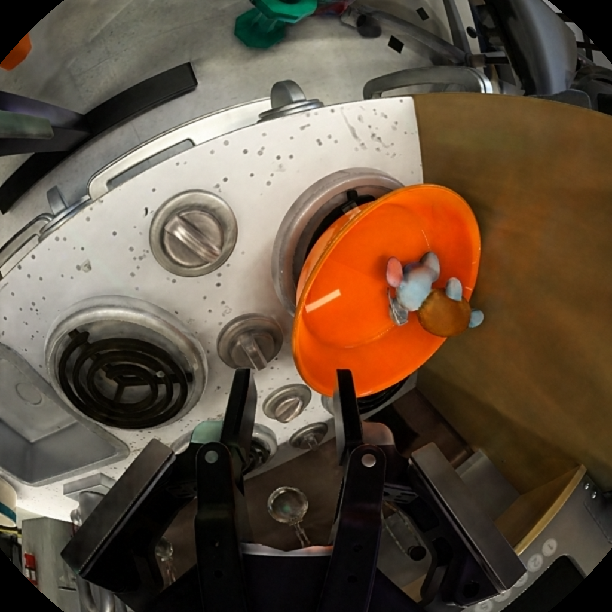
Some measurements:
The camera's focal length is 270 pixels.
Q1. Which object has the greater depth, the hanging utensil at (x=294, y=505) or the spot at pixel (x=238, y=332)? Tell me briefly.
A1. The hanging utensil at (x=294, y=505) lies farther out.

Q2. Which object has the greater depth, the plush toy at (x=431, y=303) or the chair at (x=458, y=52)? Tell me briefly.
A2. The chair lies farther out.

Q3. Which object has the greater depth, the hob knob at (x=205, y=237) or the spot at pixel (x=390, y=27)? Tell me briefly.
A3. The spot at pixel (x=390, y=27) lies farther out.

